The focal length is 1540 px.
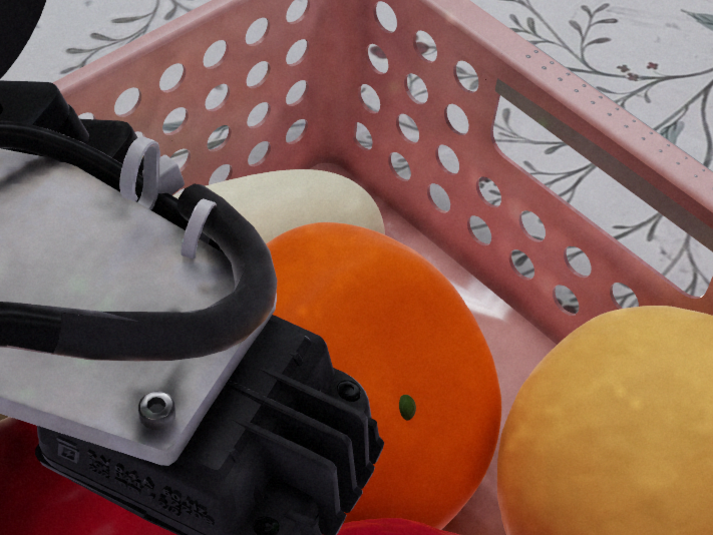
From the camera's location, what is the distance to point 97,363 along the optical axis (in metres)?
0.24

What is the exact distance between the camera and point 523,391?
0.37 metres

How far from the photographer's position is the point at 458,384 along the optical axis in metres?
0.36

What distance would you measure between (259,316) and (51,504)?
112 millimetres

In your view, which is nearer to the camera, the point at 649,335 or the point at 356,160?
the point at 649,335

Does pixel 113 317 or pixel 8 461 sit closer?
pixel 113 317

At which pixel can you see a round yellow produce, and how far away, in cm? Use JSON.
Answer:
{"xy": [649, 465], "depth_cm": 33.7}

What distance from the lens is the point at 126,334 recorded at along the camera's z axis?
0.20m

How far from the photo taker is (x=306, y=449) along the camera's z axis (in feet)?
0.78

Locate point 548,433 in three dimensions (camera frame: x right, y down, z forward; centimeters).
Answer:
(4.4, 3.8, 35.1)

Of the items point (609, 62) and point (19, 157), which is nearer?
point (19, 157)

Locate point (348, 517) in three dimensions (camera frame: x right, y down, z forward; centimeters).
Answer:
(-0.2, 5.6, 34.7)

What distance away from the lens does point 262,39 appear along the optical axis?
0.43 m

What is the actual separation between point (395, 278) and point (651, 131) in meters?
0.08

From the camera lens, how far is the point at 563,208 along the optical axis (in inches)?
16.34

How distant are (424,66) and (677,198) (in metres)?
0.09

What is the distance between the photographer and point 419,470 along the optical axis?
0.36 m

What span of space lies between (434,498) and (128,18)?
237 mm
